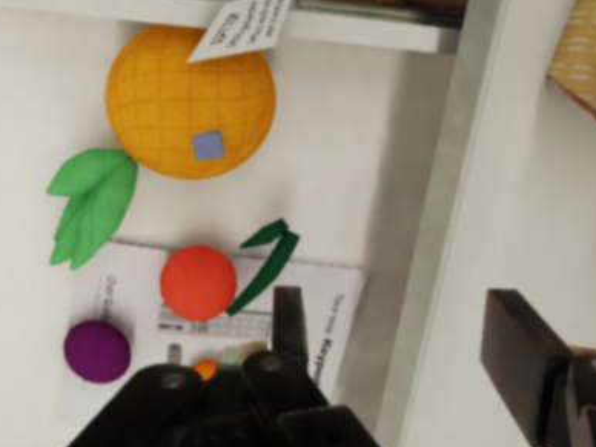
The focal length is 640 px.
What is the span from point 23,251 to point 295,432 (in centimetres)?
37.6

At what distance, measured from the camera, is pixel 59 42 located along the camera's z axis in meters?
0.38

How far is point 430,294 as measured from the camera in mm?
331

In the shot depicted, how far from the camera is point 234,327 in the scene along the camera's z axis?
48.3 centimetres

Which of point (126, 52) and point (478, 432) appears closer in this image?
point (126, 52)

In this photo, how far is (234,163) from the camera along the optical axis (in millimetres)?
371

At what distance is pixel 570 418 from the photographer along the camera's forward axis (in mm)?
116

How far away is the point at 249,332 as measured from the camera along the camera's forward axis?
48.9cm

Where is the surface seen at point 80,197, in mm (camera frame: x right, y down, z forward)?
(-131, -16, 379)

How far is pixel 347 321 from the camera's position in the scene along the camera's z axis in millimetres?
510

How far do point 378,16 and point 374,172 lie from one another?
0.11 metres

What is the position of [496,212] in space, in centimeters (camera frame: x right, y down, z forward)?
(9.5, -0.5, 32.0)

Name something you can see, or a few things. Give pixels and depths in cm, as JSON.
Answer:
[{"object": "plush plum", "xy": [109, 358], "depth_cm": 42.5}, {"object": "red plush fruit", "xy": [211, 292], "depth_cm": 41.5}, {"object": "orange plush pineapple", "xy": [205, 112], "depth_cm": 33.4}]

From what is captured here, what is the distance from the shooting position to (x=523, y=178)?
1.039 ft

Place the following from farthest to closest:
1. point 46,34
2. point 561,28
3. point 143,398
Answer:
point 46,34
point 561,28
point 143,398

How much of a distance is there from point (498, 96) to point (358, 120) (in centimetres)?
16.6

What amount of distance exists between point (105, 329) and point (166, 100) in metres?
0.18

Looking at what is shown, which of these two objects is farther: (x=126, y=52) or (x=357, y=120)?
(x=357, y=120)
